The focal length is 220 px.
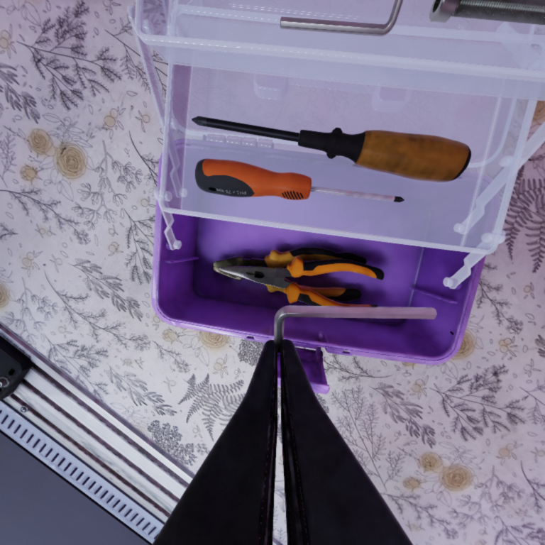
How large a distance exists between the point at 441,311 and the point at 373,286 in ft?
0.213

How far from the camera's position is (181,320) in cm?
19.4

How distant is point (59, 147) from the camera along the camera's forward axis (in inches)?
9.94

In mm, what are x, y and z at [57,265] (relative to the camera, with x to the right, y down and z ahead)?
(-266, -9, 273)

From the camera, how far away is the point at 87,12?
9.08 inches

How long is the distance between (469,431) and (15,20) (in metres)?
0.697

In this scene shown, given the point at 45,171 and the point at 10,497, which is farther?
the point at 10,497

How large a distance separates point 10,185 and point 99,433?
33.6 centimetres

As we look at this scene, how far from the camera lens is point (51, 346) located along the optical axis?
0.955 feet

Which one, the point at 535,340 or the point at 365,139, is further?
the point at 535,340

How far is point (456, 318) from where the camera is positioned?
187 millimetres

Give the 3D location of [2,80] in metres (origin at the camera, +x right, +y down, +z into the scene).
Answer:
(-0.301, -0.214, 0.245)

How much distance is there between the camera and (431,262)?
8.86 inches

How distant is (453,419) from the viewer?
0.886ft

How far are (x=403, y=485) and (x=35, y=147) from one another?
61.4 centimetres

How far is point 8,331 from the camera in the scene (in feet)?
0.966

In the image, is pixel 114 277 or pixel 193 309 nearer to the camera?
pixel 193 309
